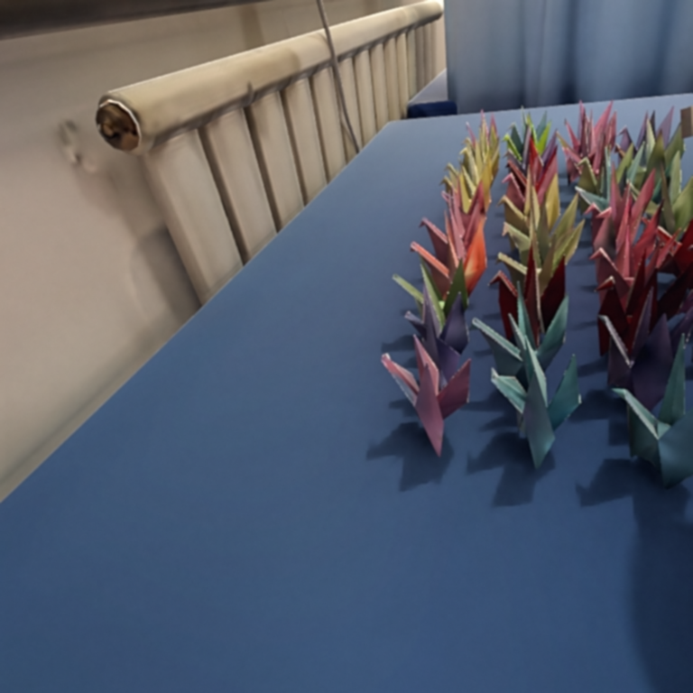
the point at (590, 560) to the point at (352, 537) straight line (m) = 0.103
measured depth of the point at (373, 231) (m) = 0.459
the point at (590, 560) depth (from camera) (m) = 0.175
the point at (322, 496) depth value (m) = 0.217
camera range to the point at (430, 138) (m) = 0.713
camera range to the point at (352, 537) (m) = 0.198
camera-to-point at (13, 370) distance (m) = 0.327
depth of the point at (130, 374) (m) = 0.427
